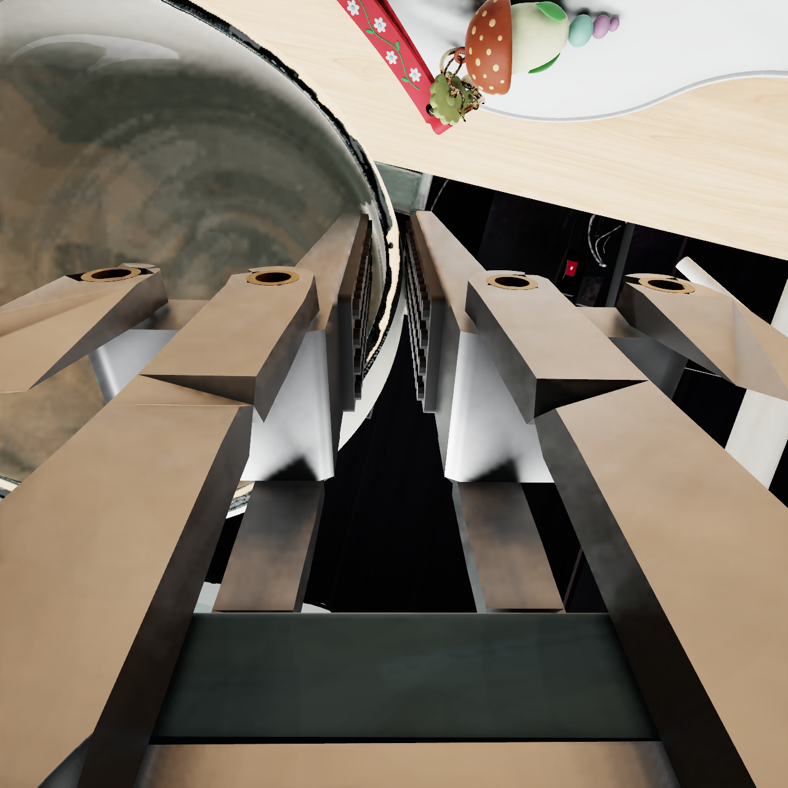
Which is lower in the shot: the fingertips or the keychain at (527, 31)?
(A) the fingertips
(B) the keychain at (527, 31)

A

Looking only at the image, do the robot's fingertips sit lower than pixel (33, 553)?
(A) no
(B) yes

A

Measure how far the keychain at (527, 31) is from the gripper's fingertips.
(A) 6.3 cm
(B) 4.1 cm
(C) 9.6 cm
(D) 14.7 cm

D

